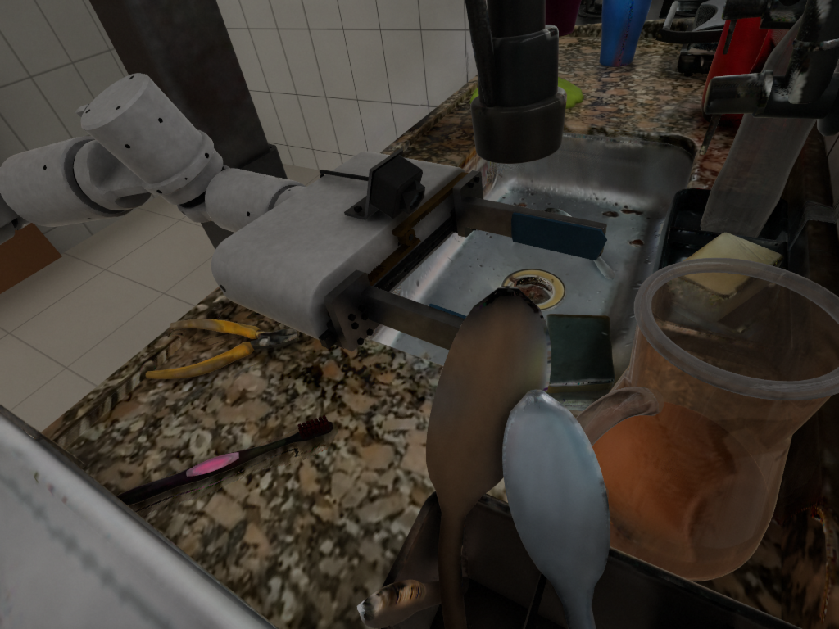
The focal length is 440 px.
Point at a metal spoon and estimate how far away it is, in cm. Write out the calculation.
Pixel: (551, 495)
Opposite edges: (513, 521), (607, 498)
Span in the image = √((607 − 513)² + (521 − 498)²) = 97 px
True span ≈ 3.7 cm
Distance from the camera = focal length × true span / span in the image = 440 × 3.7 / 97 = 16.8 cm
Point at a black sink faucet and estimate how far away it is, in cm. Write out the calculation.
Pixel: (512, 104)
Opposite edges: (477, 82), (557, 78)
Span in the image = √((557 − 477)² + (82 − 78)²) = 80 px
True span ≈ 4.0 cm
Distance from the camera = focal length × true span / span in the image = 440 × 4.0 / 80 = 22.0 cm
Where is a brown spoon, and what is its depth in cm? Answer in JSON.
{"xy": [472, 445], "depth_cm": 17.1}
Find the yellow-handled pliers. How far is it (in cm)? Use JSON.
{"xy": [252, 331], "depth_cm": 44.4}
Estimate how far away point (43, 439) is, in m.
0.326
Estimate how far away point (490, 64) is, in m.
0.210
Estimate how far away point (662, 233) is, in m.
0.484
